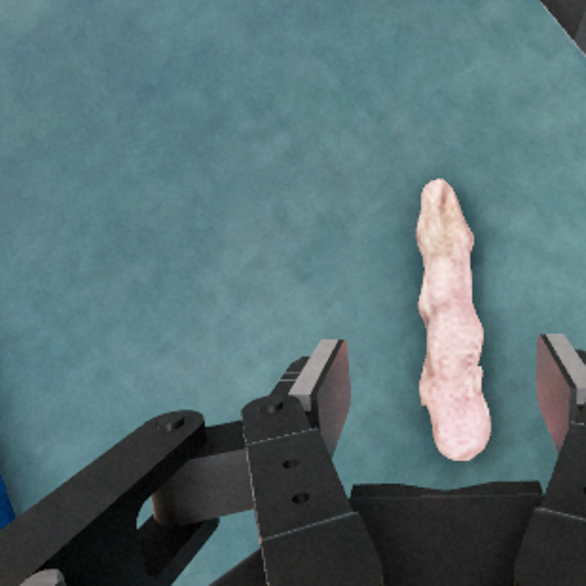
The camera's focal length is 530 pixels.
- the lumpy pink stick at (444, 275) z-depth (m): 0.189
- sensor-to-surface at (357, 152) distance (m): 0.228
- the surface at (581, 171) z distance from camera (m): 0.198
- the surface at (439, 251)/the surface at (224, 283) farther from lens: surface at (224, 283)
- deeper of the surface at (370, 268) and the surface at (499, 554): surface at (370, 268)
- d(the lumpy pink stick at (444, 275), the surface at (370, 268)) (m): 0.037
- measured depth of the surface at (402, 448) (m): 0.203
